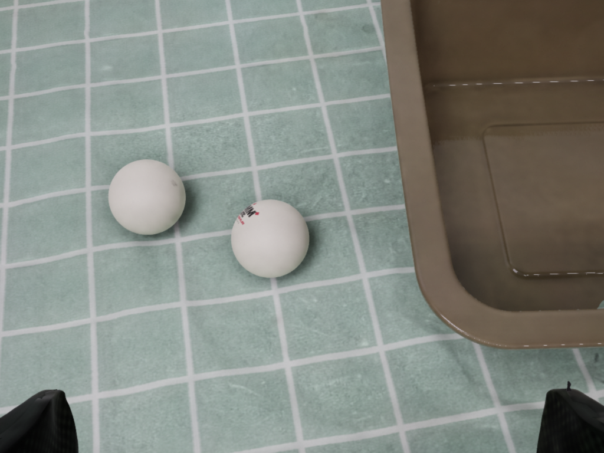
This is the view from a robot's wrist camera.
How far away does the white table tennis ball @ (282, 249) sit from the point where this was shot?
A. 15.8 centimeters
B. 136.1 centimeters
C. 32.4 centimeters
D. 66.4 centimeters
C
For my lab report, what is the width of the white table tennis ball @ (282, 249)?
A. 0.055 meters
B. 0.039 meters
B
